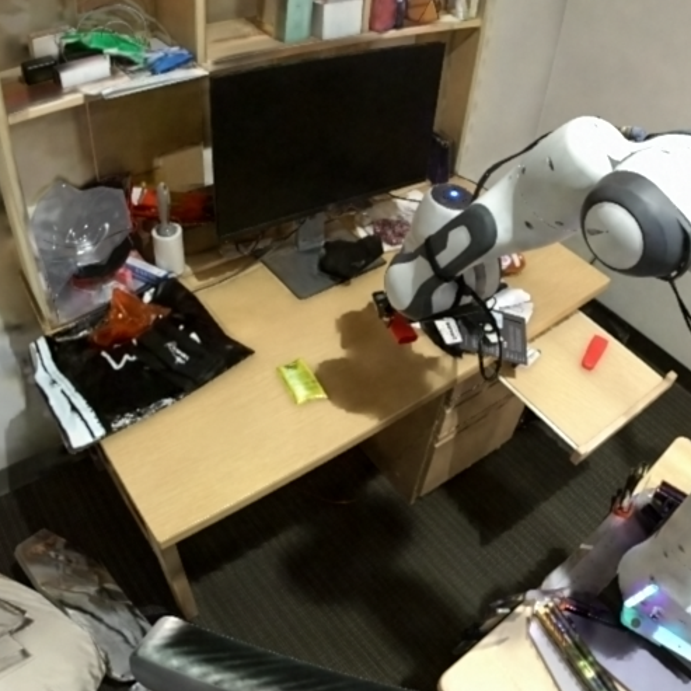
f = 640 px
Is the camera closer to the pullout tray at (x=552, y=373) than to the black computer monitor at (x=307, y=115)?
No

How far from the camera would you say the black plastic bag at (x=89, y=401) is?
1.12 m

Which is closer: the white box at (x=335, y=20), the drawer at (x=484, y=439)?
The white box

In terms of depth, which comes first from the camera: the surface at (x=687, y=634) or the surface at (x=348, y=387)?
The surface at (x=687, y=634)

How much distance separates the camera from the surface at (x=487, y=122)?
2.15 m

Quick one: depth of the surface at (x=428, y=6)?
1.37 m

What's the range from the camera to the surface at (x=213, y=279)?
1.42 m

Tell me how much more distant the surface at (x=101, y=527) is than the surface at (x=341, y=112).
0.56 m

